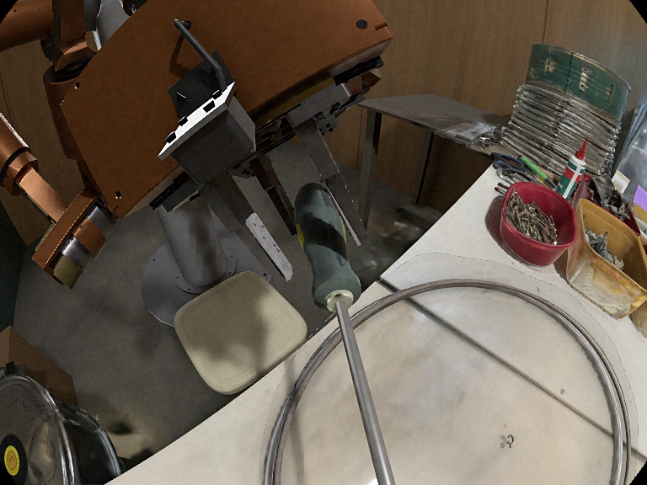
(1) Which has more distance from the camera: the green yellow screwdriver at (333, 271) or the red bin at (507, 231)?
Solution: The red bin
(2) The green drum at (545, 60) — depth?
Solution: 464 mm
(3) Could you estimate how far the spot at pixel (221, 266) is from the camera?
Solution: 893 mm
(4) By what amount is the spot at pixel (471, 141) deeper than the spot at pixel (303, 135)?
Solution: 614 mm
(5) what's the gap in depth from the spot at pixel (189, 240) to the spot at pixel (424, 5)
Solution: 381 mm
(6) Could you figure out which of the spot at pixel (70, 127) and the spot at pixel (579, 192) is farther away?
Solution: The spot at pixel (579, 192)
